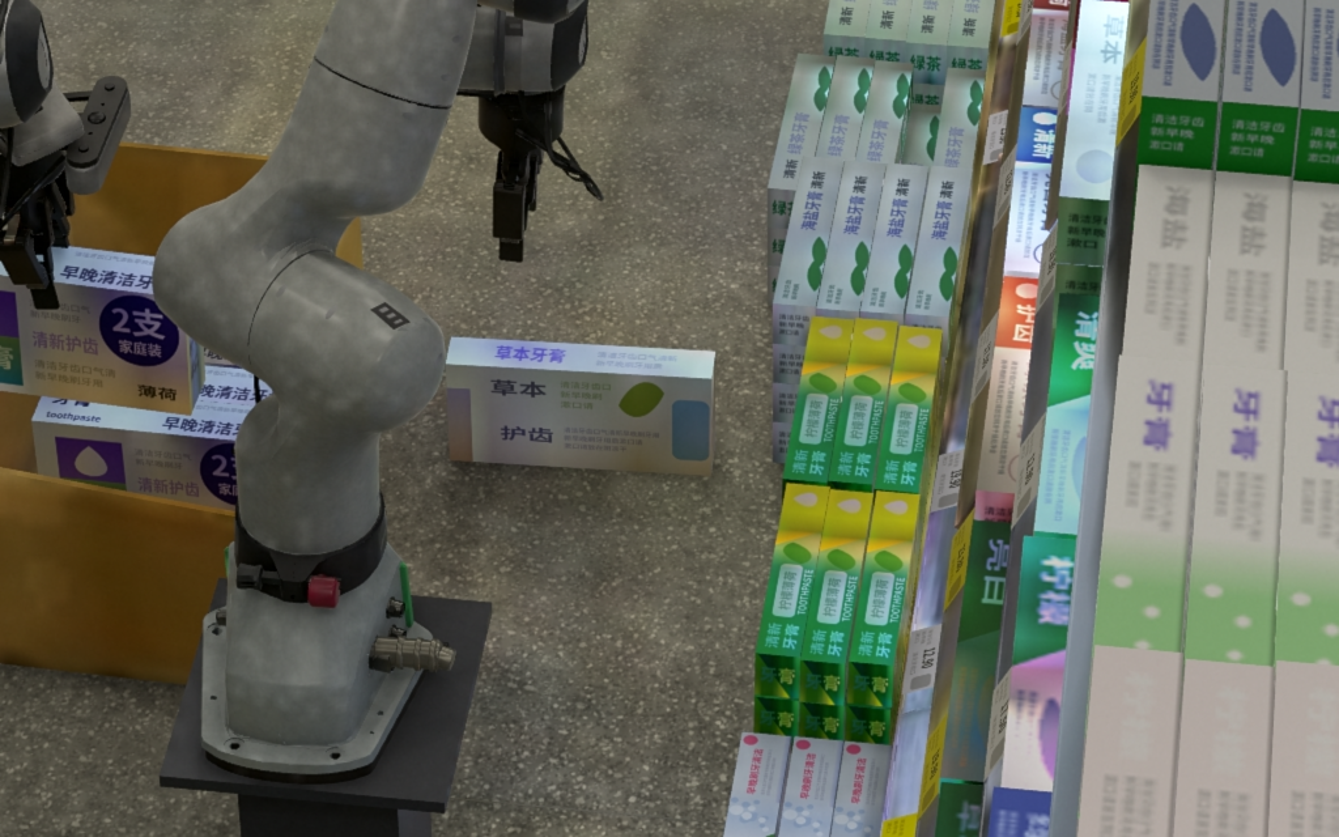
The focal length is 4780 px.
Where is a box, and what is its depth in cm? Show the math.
Pixel: (645, 390)
Opposite edges: (447, 398), (715, 413)
Size in pixels = sqrt((715 - 447)**2 + (413 - 398)**2) = 268 px
True size ~ 24.9 cm
Depth = focal length * true size / size in pixels = 4780 * 24.9 / 268 = 444.1 cm
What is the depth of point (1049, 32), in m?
3.521
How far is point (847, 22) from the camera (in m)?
4.763
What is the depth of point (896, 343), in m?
4.336
